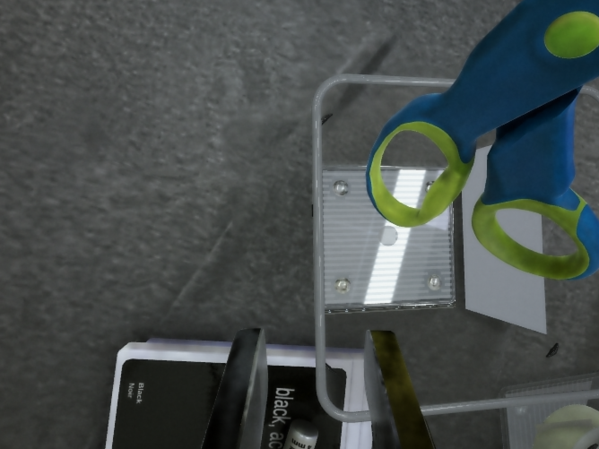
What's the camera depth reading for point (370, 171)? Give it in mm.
I'd say 138 mm.
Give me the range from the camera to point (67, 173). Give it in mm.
The depth is 159 mm.
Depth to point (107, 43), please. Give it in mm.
Estimated at 160 mm.
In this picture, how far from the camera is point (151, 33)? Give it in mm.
Maybe 162 mm.
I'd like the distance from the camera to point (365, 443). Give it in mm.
Estimated at 157 mm.
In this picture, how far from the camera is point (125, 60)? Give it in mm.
I'd estimate 161 mm.
